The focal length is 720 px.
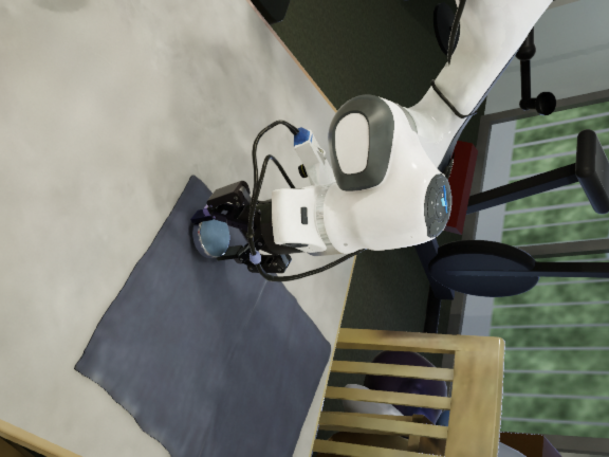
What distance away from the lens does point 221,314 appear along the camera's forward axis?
3.360 feet

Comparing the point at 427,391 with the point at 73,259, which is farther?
the point at 427,391

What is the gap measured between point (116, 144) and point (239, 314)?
31.6 cm

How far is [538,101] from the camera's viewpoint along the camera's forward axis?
1229 mm

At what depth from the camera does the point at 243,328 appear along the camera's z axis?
3.473 feet

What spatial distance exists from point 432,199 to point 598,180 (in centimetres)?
159.2

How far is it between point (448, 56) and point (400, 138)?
0.109 meters

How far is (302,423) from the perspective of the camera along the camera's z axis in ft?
3.786

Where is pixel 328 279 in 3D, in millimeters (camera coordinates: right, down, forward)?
(42, 90, 1266)

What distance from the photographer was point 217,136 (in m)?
1.062

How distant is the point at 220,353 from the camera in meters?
1.013

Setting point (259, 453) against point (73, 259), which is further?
point (259, 453)

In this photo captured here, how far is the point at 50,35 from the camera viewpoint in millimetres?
835

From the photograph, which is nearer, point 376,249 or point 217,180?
point 376,249

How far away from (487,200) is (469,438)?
3.945 feet

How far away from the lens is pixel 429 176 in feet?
2.593

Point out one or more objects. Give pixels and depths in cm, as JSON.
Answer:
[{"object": "wooden chair", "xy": [472, 404], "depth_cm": 147.7}, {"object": "silver lid", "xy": [209, 241], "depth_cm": 98.6}]

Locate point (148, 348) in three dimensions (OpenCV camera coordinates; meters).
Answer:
(-0.199, 0.153, 0.905)
